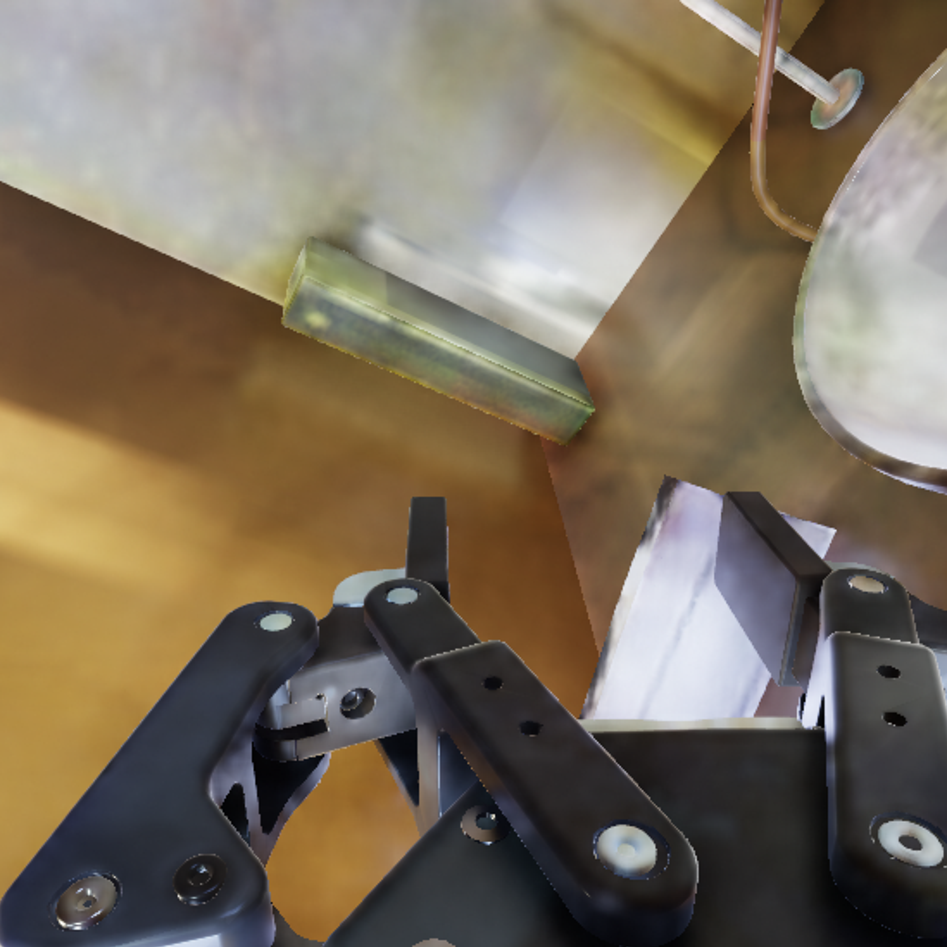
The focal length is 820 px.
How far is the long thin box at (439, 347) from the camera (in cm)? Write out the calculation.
Physical size ≈ 12.7 cm
Opposite edges: (289, 277), (588, 417)
Size in the image = √((588 - 289)² + (417 - 277)²) = 330 px
Depth = focal length × physical size / size in the image = 820 × 12.7 / 330 = 31.6 cm
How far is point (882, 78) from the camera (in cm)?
24.3
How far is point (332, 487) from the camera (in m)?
0.27
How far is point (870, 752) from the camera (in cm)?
8.4
